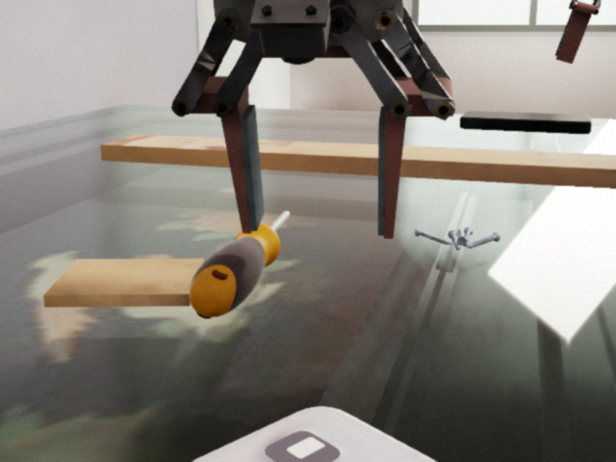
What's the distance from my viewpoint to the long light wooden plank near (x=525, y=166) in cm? 67.6
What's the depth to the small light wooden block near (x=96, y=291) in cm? 39.3
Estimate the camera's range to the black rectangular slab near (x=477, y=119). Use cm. 101.2
